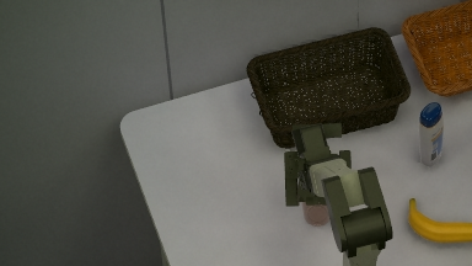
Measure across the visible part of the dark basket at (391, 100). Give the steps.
Real size ≈ 29.2 cm
Edges: (259, 105), (402, 69)
Size in the image = sqrt((402 - 259)^2 + (105 - 69)^2) = 147 px
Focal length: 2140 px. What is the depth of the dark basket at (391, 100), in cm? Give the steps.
Depth = focal length * real size / size in the image = 2140 * 29.2 / 147 = 425.1 cm
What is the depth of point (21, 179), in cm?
431.4
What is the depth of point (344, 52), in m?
4.242
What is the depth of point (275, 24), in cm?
418.1
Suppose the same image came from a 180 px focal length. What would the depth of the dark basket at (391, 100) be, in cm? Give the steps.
Depth = focal length * real size / size in the image = 180 * 29.2 / 147 = 35.8 cm
